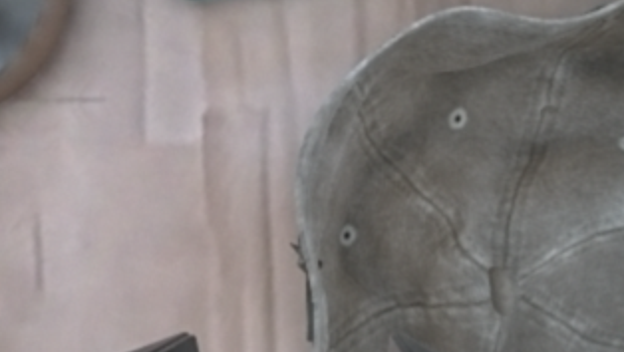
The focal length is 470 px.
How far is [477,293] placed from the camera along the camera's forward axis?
0.153 metres

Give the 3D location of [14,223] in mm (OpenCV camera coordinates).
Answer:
(-112, 17, 189)

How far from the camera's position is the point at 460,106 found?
0.605 ft

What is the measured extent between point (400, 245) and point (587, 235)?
6.3cm

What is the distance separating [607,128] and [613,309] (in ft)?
0.215

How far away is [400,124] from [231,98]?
0.070 m

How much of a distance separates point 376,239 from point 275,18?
0.101 metres

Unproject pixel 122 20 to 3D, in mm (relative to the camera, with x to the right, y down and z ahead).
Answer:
(-77, -64, 194)

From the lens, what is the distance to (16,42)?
17.4 centimetres

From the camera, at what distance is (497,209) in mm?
169

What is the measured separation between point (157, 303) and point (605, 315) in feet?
0.546

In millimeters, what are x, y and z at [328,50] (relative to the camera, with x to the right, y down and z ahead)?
(8, -54, 198)

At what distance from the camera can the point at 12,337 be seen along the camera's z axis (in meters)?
0.188

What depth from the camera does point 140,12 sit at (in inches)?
7.67

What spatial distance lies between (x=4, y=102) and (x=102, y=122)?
3.8cm

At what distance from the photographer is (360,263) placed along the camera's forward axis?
0.634 ft

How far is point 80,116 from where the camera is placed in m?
0.192

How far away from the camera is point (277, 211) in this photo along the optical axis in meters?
0.194
